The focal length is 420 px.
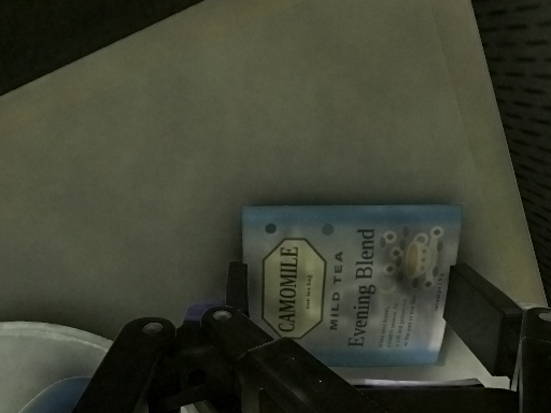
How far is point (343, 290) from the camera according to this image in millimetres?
156

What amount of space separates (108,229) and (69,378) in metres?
0.061

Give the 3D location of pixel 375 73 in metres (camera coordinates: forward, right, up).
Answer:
(0.147, 0.034, 0.046)

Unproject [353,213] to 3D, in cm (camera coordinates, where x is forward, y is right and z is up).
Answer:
(15.1, 2.7, -0.2)

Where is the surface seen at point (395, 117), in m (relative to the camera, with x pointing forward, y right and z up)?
(0.152, 0.042, 0.031)

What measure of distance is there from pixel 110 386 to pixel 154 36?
109 millimetres

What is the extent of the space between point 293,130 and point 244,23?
4.0 centimetres

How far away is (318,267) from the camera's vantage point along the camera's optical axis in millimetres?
153

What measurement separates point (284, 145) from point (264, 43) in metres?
0.035

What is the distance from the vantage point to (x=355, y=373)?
7.11 inches

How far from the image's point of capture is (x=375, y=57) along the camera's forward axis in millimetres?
146

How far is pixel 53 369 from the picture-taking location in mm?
160

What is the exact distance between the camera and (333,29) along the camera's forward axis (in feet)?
0.466

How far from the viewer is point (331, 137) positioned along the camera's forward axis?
0.499 feet

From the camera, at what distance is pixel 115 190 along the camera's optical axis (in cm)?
15.1

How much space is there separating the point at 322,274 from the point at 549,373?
76mm

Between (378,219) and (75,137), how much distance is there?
112mm

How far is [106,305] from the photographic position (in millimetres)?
164
